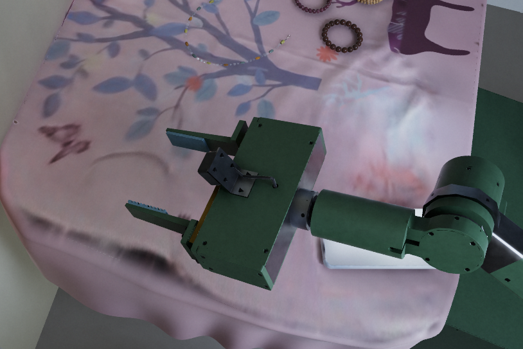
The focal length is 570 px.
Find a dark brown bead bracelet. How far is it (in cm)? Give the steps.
Position in the image: (344, 49)
Endpoints: (322, 36), (362, 36)
Size in pixels = 362 - 322 = 40 px
Real size: about 6.1 cm
Depth = focal length * real size / size in pixels = 570 * 6.1 / 40 = 86.9 cm
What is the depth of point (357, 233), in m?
0.48
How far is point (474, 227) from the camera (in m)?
0.45
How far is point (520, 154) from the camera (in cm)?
110.8
